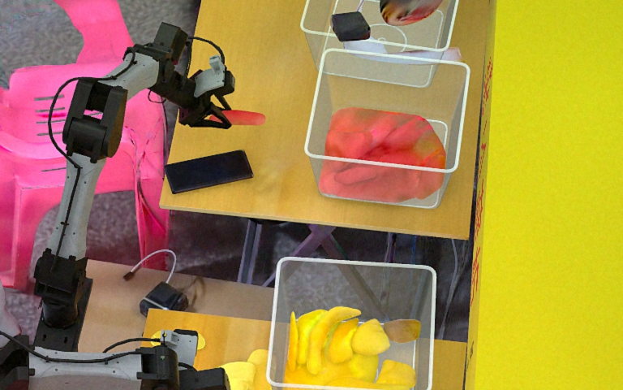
* **depth to the surface at (88, 344):** 4.67 m
* **range to the clear bin seen at (448, 87):** 4.55 m
* **the black phone seen at (225, 164) z distance from camera:** 4.50 m
* **the surface at (123, 285) depth (from camera):** 4.77 m
* **sensor-to-surface at (35, 123) distance:** 4.93 m
